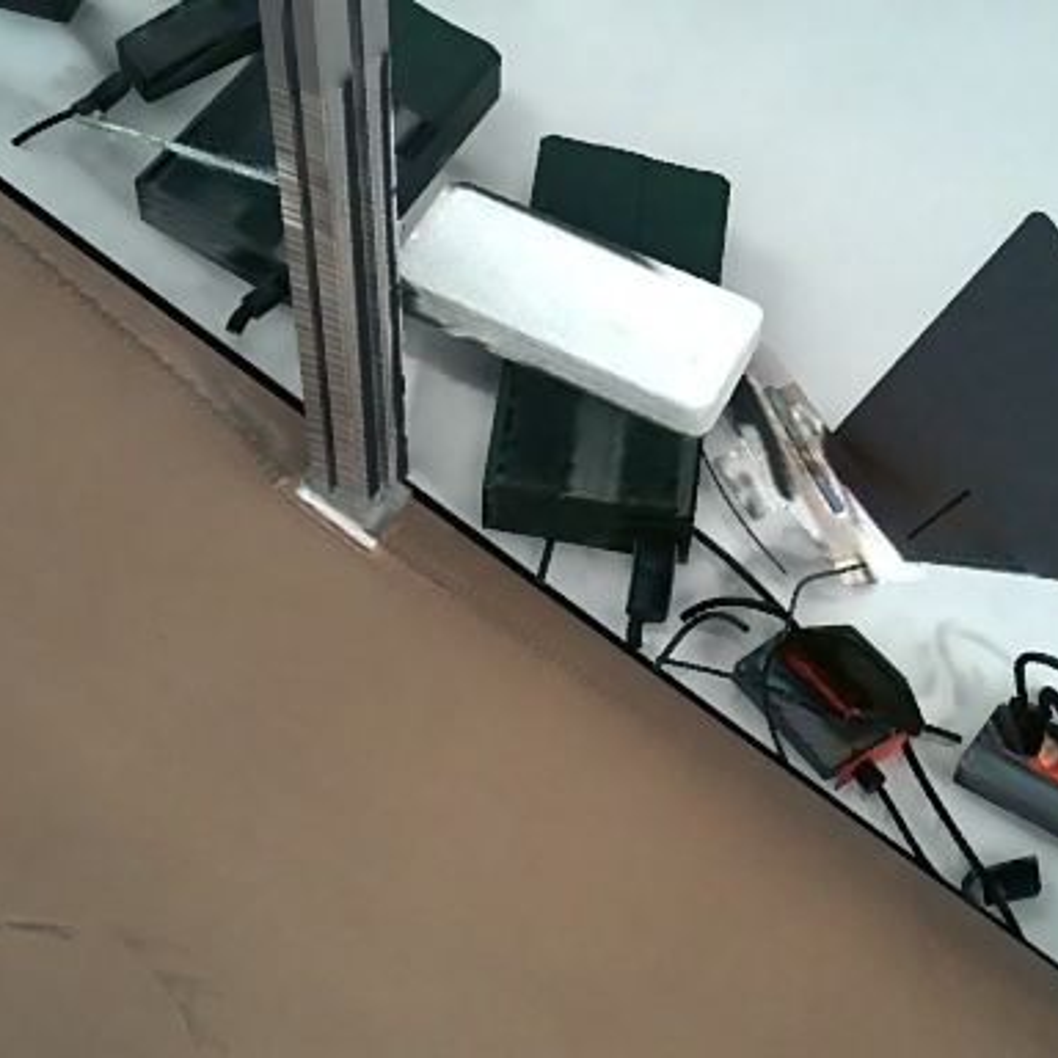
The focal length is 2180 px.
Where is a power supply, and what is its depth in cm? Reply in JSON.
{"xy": [648, 486], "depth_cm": 128.6}
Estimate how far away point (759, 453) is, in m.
1.370
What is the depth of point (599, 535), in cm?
131.1
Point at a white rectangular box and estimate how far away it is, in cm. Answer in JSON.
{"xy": [593, 334], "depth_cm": 131.0}
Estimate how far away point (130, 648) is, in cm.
124.4
